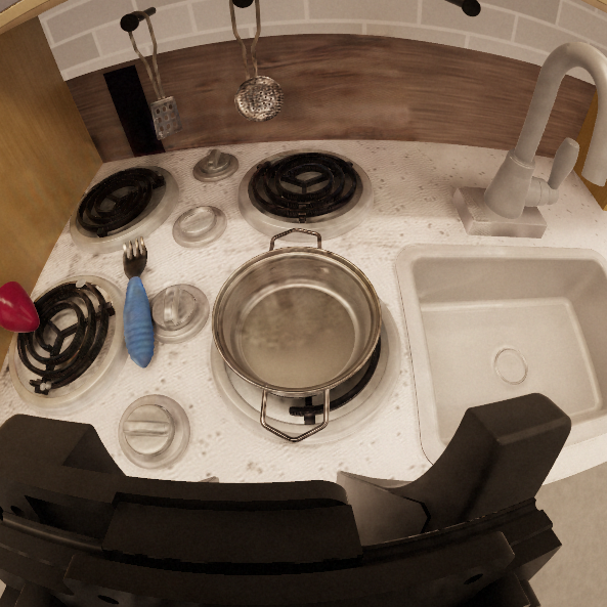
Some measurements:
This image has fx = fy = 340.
Euclidean the silver hanging strainer seen at (268, 115)–the grey hanging slotted turner seen at (169, 132):
10.9 cm
the stove knob seen at (146, 440) compared to the grey hanging slotted turner seen at (169, 132), nearer:
the stove knob
z offset the silver hanging strainer seen at (268, 115) from the tap spout seen at (567, 53):
15.6 cm
nearest pick (the spot at pixel (128, 243), the silver metal pot seen at (279, 296)):
the silver metal pot seen at (279, 296)
